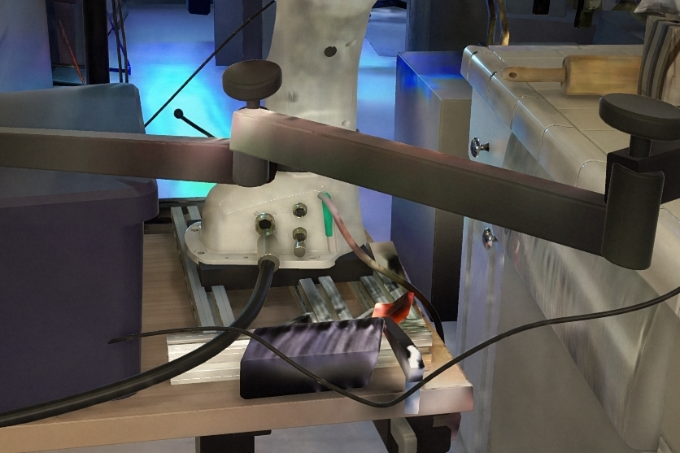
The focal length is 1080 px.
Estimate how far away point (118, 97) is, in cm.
134.1
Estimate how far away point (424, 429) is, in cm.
112.3
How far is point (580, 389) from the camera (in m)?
1.291
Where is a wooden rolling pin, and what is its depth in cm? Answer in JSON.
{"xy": [620, 76], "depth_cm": 150.2}
